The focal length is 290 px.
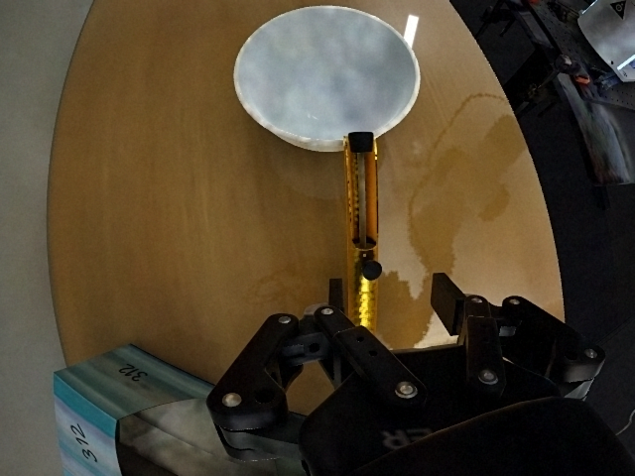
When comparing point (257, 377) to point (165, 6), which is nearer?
point (257, 377)

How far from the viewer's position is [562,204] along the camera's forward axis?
1.012 metres

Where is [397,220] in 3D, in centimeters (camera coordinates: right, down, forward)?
(6.4, -1.4, 22.2)

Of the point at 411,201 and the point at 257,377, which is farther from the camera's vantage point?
the point at 411,201

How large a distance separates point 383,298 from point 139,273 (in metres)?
0.213

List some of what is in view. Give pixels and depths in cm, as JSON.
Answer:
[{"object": "bowl", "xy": [343, 52], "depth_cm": 20.9}, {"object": "gold desoldering pump", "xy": [362, 192], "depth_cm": 16.1}, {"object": "striped cardboard box", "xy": [116, 397], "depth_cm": 13.7}]

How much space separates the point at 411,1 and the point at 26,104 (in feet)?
1.651

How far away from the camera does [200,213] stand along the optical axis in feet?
0.748

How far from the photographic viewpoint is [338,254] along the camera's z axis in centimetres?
22.1

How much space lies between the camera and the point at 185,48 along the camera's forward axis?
25.0 centimetres

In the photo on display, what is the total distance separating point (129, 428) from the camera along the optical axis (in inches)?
7.60

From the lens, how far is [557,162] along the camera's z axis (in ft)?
3.391

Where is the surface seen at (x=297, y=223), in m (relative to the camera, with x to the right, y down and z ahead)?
(-0.016, -0.011, 0.225)

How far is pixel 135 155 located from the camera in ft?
0.778

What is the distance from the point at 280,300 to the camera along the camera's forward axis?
219 millimetres

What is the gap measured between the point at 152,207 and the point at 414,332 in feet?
0.821

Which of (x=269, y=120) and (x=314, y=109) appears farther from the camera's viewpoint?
(x=314, y=109)

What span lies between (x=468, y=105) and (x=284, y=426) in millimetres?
290
